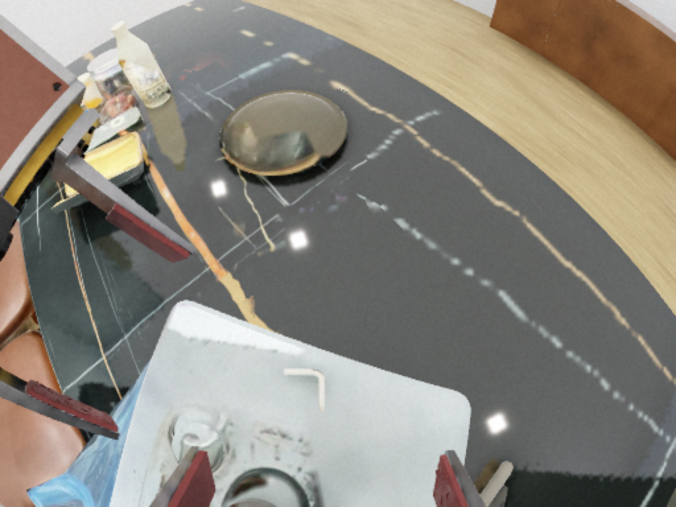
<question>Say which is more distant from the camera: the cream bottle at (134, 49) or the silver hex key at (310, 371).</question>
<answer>cream bottle</answer>
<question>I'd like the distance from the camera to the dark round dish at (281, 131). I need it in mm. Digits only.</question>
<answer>496</answer>
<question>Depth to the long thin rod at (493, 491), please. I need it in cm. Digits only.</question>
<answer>27.6</answer>
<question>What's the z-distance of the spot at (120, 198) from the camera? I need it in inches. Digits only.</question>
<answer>5.1</answer>
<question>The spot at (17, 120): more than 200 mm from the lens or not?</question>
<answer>no</answer>
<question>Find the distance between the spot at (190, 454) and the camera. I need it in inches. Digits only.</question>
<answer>4.0</answer>
